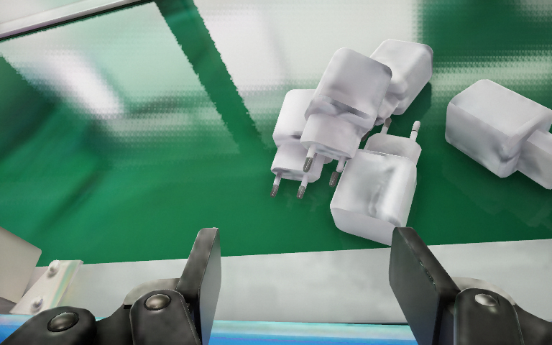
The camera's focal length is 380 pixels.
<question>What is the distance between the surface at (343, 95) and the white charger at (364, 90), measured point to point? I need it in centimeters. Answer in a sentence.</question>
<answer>The vector from the surface at (343, 95) to the white charger at (364, 90) has a length of 1.4 cm.</answer>
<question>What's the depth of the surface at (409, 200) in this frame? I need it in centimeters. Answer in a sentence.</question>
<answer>The surface at (409, 200) has a depth from the camera of 20.9 cm.</answer>
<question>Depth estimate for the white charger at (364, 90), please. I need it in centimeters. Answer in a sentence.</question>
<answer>In this image, the depth of the white charger at (364, 90) is roughly 22.3 cm.</answer>
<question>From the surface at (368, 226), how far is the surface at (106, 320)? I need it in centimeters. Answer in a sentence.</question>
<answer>The distance from the surface at (368, 226) to the surface at (106, 320) is 14.8 cm.</answer>
